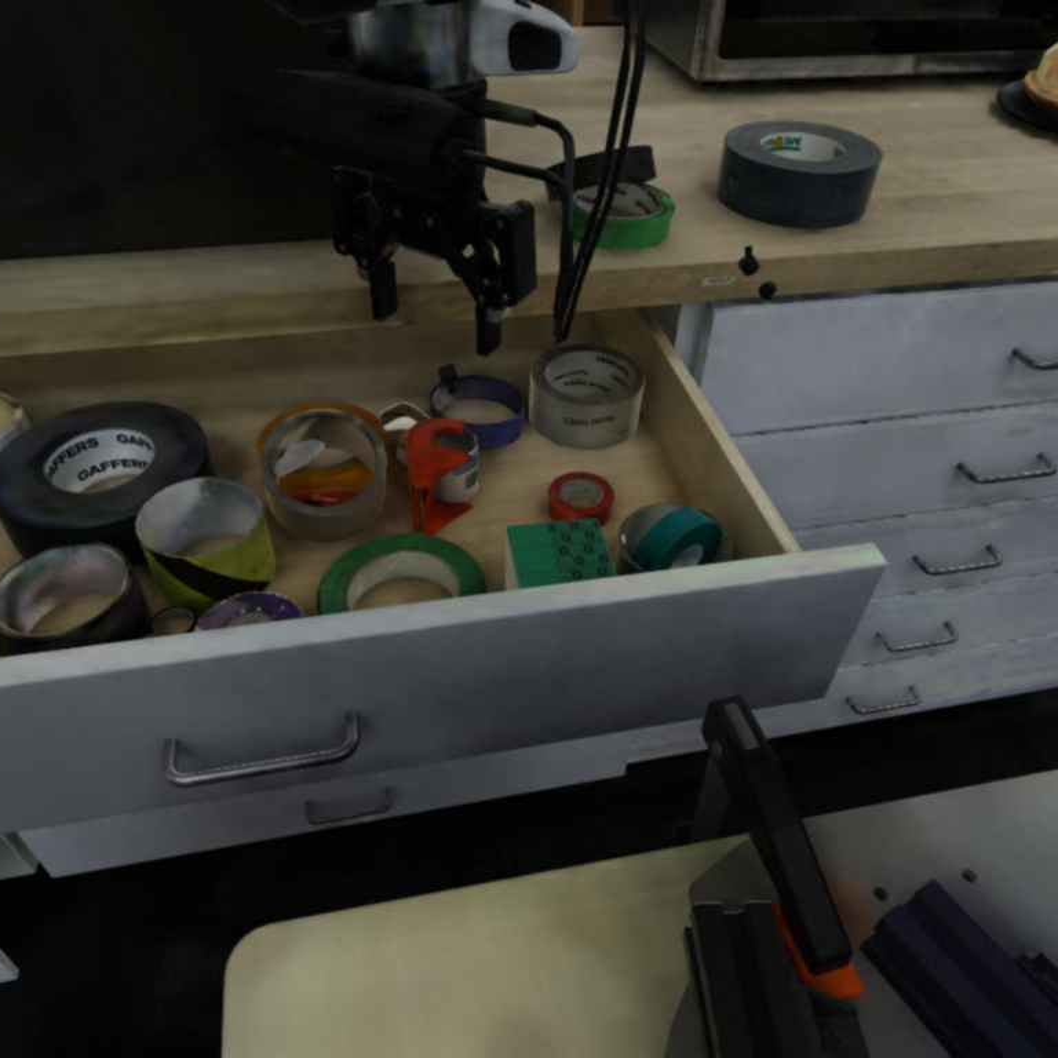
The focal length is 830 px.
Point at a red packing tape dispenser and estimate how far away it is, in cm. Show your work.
Position in the image: (442, 493)
Endpoints: (439, 417), (448, 523)
Apparent span = √((448 - 439)² + (523 - 417)²) = 106 px
Physical span ≈ 8.7 cm
Depth = focal length · physical span / apparent span = 830 · 8.7 / 106 = 68.1 cm
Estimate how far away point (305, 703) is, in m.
0.477
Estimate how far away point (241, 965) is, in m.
0.275
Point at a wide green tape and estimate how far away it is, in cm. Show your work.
Position in the image: (386, 559)
Endpoints: (321, 579), (474, 559)
Apparent span = √((474 - 321)² + (579 - 559)²) = 154 px
Physical span ≈ 10.9 cm
Depth = focal length · physical span / apparent span = 830 · 10.9 / 154 = 58.7 cm
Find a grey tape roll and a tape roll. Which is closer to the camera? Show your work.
Grey tape roll: at (756, 164), depth ≈ 71.7 cm
Tape roll: at (252, 565), depth ≈ 58.5 cm
Comparison: 58.5 < 71.7
Closer to the camera: tape roll
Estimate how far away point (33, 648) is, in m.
0.513
